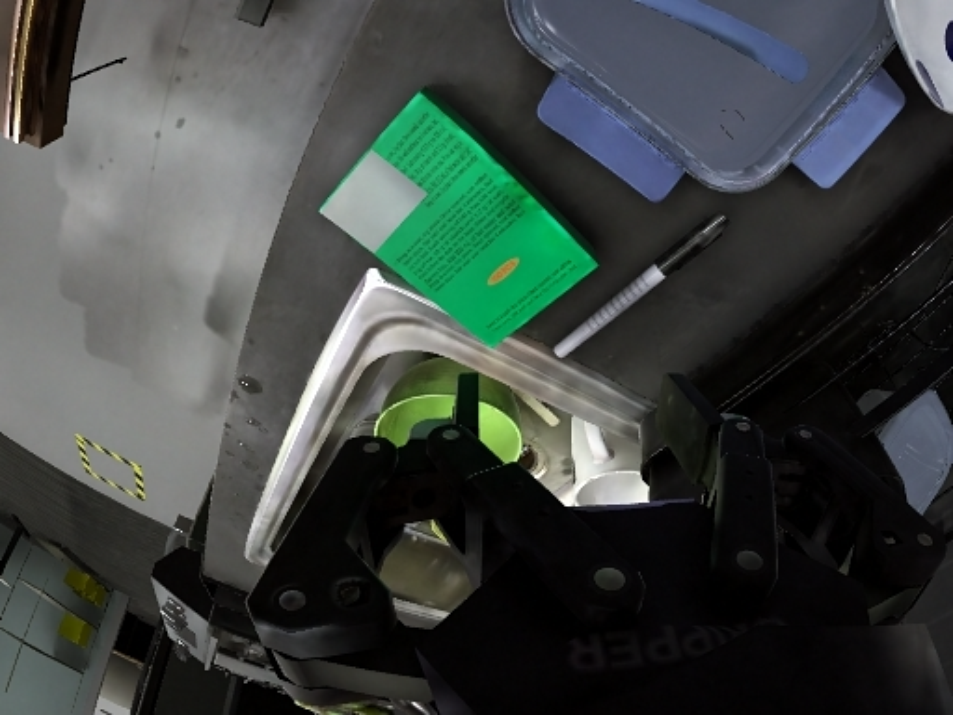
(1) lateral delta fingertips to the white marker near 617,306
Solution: right: 5.1 centimeters
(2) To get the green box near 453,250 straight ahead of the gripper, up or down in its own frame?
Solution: up
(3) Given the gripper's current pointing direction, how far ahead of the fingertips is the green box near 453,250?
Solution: 9.9 centimeters
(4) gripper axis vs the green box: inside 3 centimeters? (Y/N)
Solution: N
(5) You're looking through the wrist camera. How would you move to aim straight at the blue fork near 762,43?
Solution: right: 10.3 centimeters; up: 14.8 centimeters
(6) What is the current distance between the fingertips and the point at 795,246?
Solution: 20.1 centimeters
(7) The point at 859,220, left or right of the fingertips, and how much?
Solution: right: 20.9 centimeters
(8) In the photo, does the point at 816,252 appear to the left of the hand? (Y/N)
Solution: N
